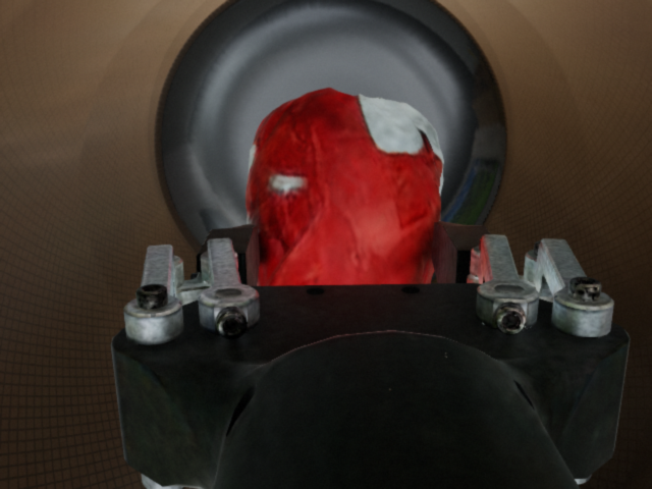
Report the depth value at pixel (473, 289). Seen from the camera, pixel (473, 289) lies at a depth of 14.1 cm.
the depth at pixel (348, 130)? Pixel (348, 130) sits 19.8 cm from the camera.
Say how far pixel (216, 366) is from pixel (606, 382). Measured point to point, pixel (216, 366) and pixel (606, 382) are 6.6 cm apart.
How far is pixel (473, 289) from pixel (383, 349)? The straight-line distance between pixel (473, 289) and pixel (383, 349) is 5.9 cm.
